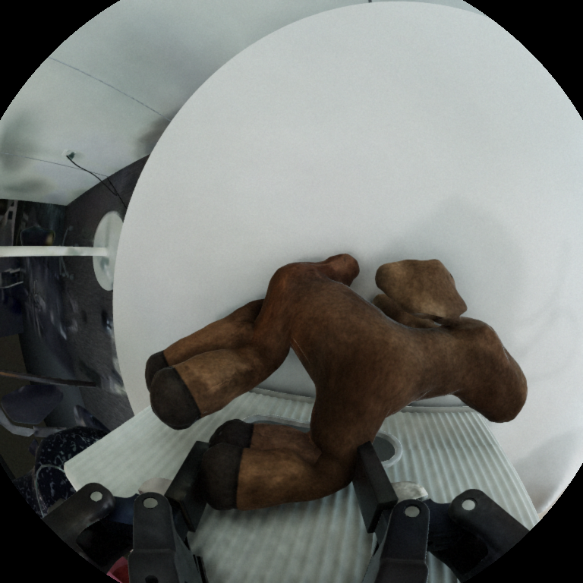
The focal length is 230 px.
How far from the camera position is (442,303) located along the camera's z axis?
0.102m

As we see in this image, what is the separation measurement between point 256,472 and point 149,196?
27.1cm

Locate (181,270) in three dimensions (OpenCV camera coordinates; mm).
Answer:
(-105, -20, 205)

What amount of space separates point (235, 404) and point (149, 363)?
0.263 ft

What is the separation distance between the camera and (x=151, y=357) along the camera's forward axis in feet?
0.382

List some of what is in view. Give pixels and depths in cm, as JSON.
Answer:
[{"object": "brown plush toy", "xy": [334, 323], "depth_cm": 9.9}, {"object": "table", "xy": [109, 231], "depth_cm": 137.1}]

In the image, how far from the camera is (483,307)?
13.2 cm

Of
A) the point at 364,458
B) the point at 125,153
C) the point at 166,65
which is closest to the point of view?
the point at 364,458

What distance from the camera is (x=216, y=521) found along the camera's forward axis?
0.062m

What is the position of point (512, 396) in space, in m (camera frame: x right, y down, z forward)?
(0.125, 0.059, 0.080)

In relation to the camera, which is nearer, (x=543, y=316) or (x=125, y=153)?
(x=543, y=316)

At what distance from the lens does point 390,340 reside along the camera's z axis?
0.287ft

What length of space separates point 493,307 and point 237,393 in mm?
186

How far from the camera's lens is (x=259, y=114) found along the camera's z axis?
17.0 centimetres

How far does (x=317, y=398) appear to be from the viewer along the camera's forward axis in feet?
0.320

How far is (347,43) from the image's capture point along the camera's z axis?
135 millimetres

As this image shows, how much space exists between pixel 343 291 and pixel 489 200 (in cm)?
14.3

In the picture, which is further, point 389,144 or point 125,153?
point 125,153
